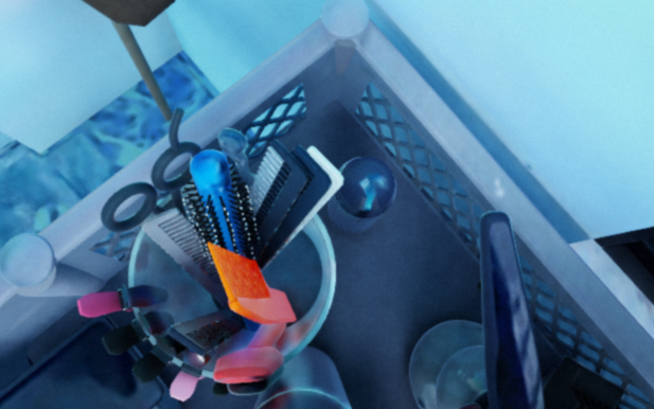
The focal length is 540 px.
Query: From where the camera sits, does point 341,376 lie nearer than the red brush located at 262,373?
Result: no
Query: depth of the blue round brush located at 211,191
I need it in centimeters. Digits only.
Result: 27.1
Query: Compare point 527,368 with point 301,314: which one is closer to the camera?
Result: point 527,368
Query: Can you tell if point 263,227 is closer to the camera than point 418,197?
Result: yes
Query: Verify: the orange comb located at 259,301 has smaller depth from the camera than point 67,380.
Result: yes
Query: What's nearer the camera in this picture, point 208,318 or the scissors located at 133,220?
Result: scissors located at 133,220
